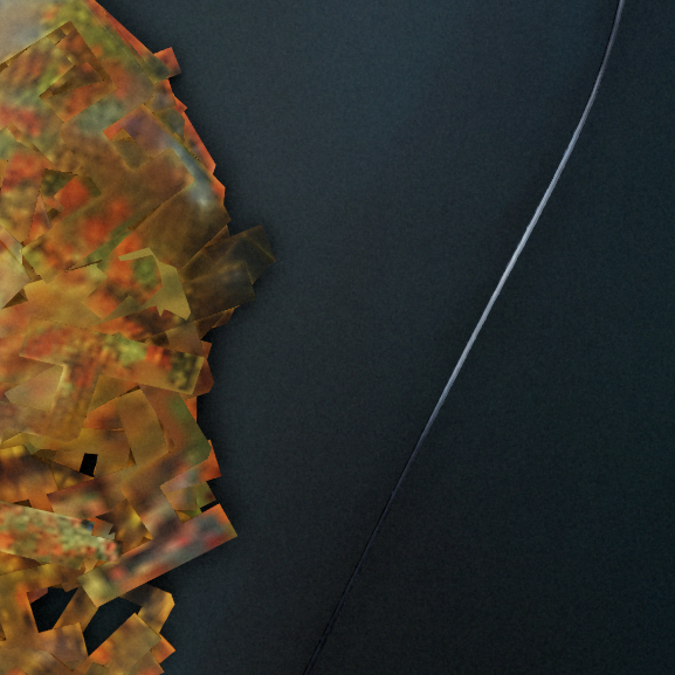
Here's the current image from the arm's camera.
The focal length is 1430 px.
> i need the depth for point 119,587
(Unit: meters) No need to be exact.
Point 119,587 sits about 0.19 meters away.
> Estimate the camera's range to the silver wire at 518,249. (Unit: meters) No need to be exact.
0.18 meters, roughly.
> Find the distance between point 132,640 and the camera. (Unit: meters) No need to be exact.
It's roughly 0.19 meters from the lens.
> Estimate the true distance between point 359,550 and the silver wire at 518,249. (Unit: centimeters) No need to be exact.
Just about 4 centimeters.
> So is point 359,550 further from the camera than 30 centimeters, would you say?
No.
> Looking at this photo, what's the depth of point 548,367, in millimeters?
It's 183 millimeters away.
